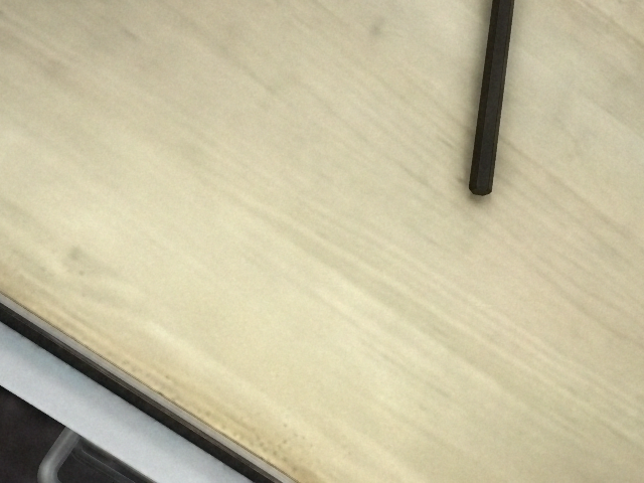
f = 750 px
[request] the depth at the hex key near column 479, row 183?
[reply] 27.7cm
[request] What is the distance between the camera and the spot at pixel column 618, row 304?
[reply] 29.1cm
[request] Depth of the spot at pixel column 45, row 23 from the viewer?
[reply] 25.4cm
